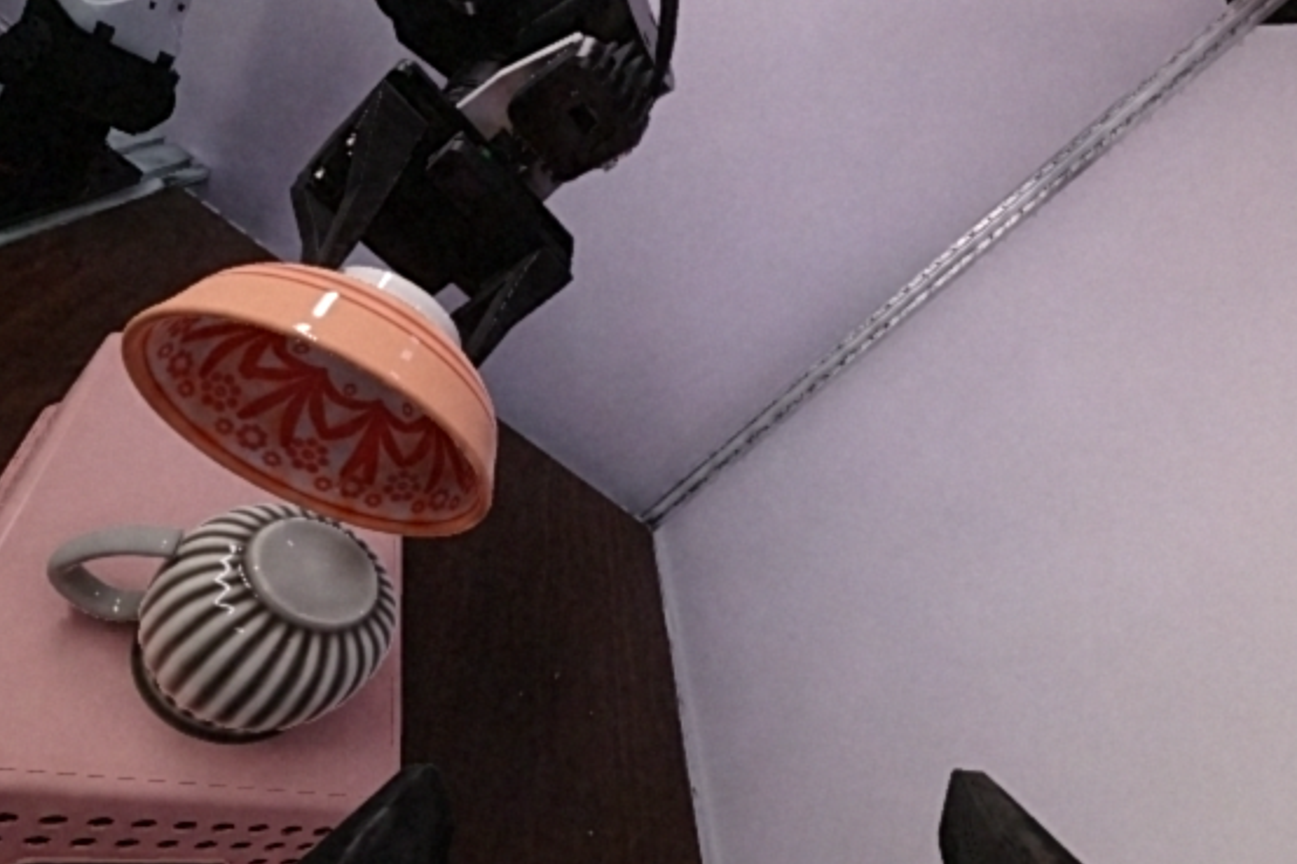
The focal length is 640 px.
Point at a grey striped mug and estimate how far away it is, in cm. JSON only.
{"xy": [296, 607], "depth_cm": 26.0}
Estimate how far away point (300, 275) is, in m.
0.175
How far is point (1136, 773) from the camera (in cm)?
42.6
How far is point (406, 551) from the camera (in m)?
0.561
